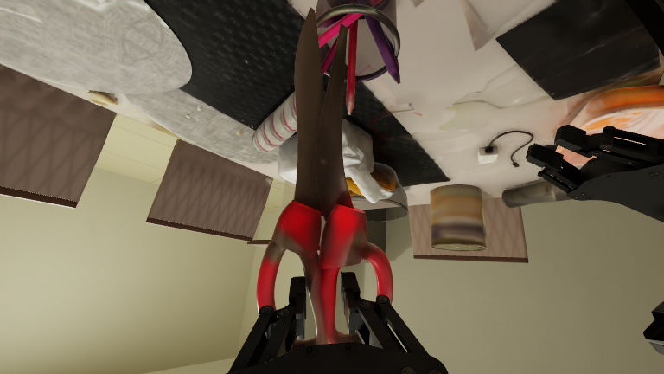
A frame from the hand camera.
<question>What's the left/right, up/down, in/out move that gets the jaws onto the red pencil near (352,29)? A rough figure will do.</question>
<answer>Expressed in the hand's own frame, the displacement to the red pencil near (352,29) is 5 cm to the right, 17 cm up and 21 cm forward.</answer>
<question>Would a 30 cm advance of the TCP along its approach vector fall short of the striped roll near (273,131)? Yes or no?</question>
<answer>yes</answer>
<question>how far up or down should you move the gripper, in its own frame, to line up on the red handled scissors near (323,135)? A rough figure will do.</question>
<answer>The gripper's vertical error to the red handled scissors near (323,135), expressed in its own frame, is 9 cm up.</answer>
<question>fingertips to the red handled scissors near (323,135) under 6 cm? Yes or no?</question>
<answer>no</answer>
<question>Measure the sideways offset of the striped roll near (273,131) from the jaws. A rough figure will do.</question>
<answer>The side offset from the fingertips to the striped roll near (273,131) works out to 7 cm to the left.</answer>
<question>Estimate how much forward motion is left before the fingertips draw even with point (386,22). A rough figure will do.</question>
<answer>The along-axis distance from the fingertips to point (386,22) works out to 13 cm.</answer>
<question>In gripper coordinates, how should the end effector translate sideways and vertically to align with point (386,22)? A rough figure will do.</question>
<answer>The sideways and vertical offset from the gripper's axis to point (386,22) is 6 cm to the right and 17 cm up.</answer>
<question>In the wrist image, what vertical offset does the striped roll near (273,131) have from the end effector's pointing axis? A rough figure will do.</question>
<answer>In the tool frame, the up-or-down offset from the tool line to the striped roll near (273,131) is 3 cm up.</answer>
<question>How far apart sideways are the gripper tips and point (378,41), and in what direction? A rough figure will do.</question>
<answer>I need to move sideways to line up with point (378,41), and the move is 7 cm to the right.</answer>
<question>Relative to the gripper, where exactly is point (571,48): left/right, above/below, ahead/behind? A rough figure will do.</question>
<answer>Your fingertips get to point (571,48) if you move the hand 34 cm to the right, 16 cm up and 23 cm forward.</answer>
